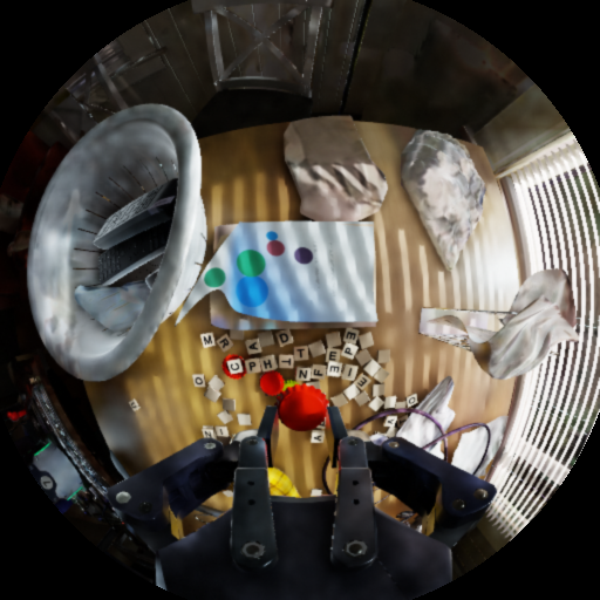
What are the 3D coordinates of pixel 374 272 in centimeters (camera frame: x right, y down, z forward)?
(9.0, -3.3, 25.5)

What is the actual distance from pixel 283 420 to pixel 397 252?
0.839 feet

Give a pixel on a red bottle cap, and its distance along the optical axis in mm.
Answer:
(305,408), 122 mm

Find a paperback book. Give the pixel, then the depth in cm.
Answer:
(268, 256), 24.9 cm

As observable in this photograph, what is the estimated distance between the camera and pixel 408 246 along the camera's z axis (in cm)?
27.9

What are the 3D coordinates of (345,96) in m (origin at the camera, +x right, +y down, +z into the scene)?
(0.176, -0.792, 0.587)

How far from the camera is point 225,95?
504 millimetres

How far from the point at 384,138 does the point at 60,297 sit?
51.5cm

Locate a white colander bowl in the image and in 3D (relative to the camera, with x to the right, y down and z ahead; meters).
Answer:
[147,141], at (-0.160, -0.166, 0.148)

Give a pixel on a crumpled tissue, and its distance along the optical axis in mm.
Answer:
(543, 316), 99 mm

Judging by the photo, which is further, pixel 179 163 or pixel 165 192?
pixel 165 192

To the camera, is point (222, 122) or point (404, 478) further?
point (222, 122)

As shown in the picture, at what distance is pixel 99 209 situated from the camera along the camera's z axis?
0.20 meters

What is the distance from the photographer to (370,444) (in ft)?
0.29

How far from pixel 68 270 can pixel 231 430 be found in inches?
12.83

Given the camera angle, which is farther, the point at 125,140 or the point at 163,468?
the point at 125,140

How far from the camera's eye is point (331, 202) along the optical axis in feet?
0.84

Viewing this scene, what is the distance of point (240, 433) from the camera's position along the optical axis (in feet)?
0.32

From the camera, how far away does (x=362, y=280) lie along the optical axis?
0.815 feet

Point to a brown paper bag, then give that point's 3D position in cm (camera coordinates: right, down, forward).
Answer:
[355,182], at (7.6, -16.0, 26.4)

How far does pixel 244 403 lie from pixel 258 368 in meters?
0.06

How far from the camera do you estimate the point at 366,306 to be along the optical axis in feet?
0.79
